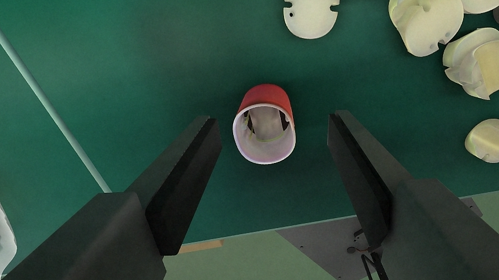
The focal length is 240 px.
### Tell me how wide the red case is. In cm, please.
roughly 2.7 centimetres

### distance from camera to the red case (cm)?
roughly 12.4 centimetres

